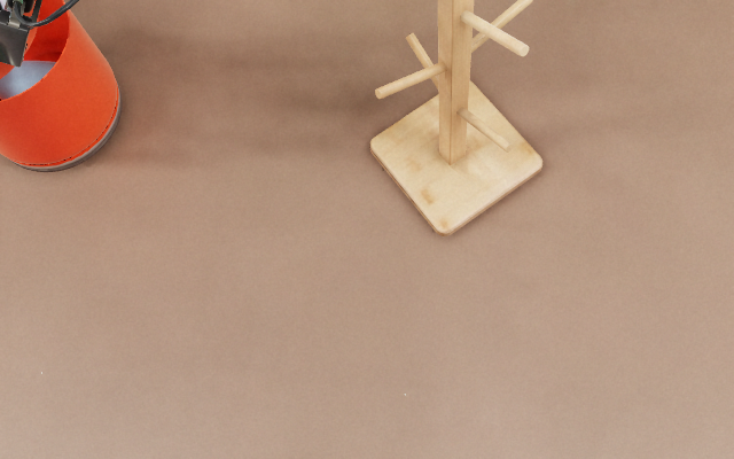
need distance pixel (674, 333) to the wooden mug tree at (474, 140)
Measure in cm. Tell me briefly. approx 33.0 cm
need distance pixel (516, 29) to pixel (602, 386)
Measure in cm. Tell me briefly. approx 48.5 cm
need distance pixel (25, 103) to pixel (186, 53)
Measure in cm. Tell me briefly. approx 25.9 cm
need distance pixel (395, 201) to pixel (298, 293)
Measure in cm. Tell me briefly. approx 16.6 cm
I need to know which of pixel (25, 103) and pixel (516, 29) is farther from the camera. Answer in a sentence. The more distant is pixel (516, 29).
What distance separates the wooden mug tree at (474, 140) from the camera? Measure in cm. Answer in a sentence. That's 100.6 cm.
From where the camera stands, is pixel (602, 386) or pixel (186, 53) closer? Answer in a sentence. That's pixel (602, 386).
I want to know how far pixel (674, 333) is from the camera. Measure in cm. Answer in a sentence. I'd estimate 91.0 cm.
